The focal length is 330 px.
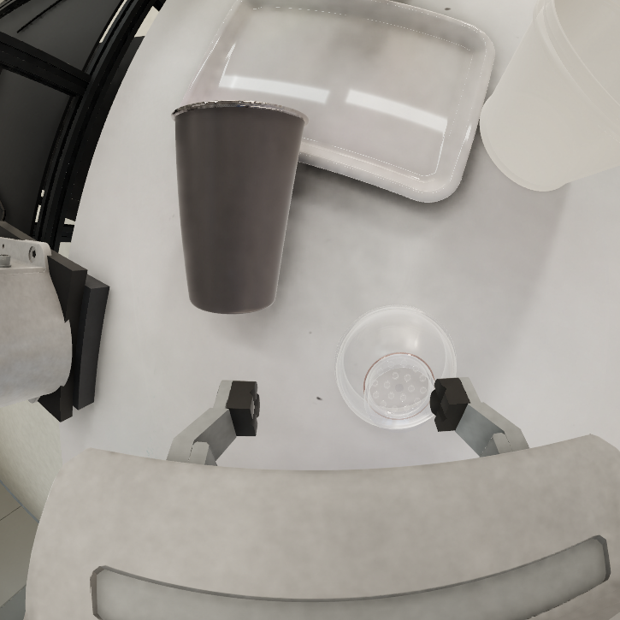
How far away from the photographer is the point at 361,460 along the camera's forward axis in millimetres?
258

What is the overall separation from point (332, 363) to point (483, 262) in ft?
0.45

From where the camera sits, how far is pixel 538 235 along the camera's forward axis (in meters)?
0.21

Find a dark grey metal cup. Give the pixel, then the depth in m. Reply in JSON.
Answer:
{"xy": [245, 156], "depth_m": 0.161}

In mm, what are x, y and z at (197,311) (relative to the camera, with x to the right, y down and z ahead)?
(-96, 1, 270)

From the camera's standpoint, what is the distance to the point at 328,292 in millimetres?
245

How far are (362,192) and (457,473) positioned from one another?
20.0 cm

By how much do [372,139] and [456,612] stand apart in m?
0.26

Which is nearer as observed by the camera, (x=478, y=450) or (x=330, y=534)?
(x=330, y=534)

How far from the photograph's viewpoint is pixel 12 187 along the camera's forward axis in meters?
0.34

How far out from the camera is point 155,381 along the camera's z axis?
290 millimetres

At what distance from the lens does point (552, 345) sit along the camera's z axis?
0.21 meters

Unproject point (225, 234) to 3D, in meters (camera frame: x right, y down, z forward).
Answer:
(-0.047, -0.042, 0.178)

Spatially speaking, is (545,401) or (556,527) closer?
(556,527)

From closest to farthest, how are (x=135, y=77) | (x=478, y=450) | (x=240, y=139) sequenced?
(x=478, y=450), (x=240, y=139), (x=135, y=77)

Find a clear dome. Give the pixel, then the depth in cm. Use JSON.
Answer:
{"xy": [358, 364], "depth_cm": 19.5}

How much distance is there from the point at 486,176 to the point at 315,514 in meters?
0.24

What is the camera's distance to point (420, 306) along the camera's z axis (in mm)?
233

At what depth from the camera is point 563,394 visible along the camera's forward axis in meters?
0.22
